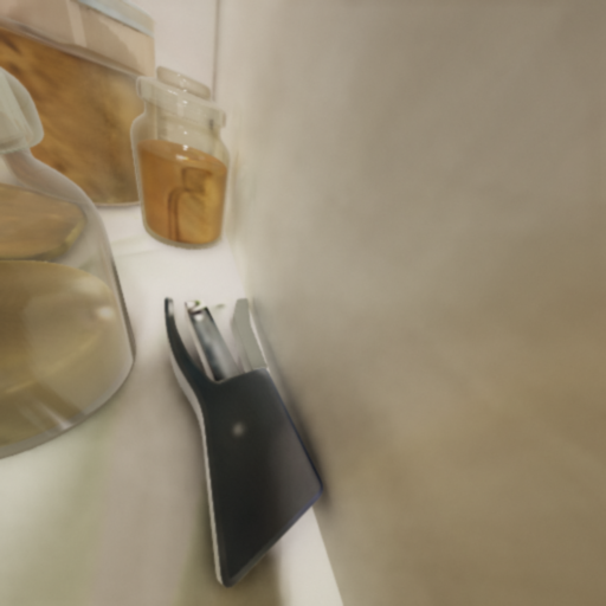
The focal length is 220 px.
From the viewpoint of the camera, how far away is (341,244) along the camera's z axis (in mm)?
80

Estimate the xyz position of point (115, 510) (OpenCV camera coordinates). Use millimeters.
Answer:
(-76, 84, 88)

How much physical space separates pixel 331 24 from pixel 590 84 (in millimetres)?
91

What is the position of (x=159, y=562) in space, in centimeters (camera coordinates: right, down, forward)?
(-5.5, 9.9, 8.2)

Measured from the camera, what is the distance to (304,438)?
112 mm

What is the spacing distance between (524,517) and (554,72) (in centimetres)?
7.5

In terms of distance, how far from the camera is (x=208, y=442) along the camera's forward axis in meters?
0.095

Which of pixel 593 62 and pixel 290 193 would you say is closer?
pixel 593 62

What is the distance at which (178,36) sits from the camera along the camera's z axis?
0.839 feet

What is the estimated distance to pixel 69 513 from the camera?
0.084 metres

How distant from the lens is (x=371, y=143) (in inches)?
2.60

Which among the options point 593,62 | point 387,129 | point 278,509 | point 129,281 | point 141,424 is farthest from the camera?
point 129,281

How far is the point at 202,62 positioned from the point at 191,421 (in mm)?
411

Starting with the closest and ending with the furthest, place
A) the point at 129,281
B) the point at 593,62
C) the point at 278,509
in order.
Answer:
the point at 593,62, the point at 278,509, the point at 129,281

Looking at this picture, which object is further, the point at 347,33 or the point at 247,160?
the point at 247,160

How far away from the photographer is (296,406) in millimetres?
119

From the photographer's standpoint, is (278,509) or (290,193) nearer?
(278,509)

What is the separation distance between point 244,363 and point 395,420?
0.104 meters

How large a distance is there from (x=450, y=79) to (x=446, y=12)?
0.048 feet

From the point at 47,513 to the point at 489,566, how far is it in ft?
0.467

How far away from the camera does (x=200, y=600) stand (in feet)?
0.260

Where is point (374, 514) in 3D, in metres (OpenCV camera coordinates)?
(0.024, 0.070, 0.071)

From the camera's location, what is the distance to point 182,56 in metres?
0.267
